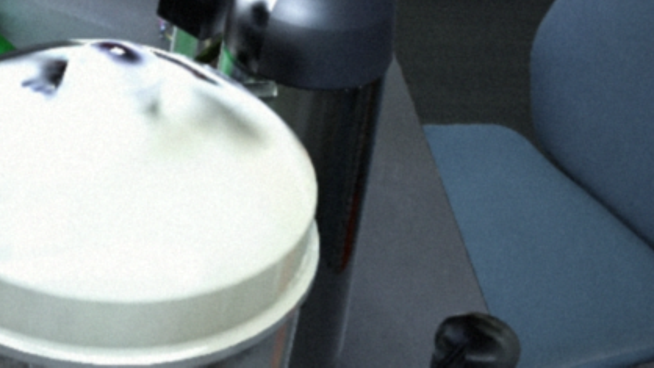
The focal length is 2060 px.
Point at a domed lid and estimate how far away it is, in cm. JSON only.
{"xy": [129, 221], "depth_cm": 97.1}
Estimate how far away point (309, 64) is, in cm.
139.3
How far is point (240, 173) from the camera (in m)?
1.010
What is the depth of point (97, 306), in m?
0.960
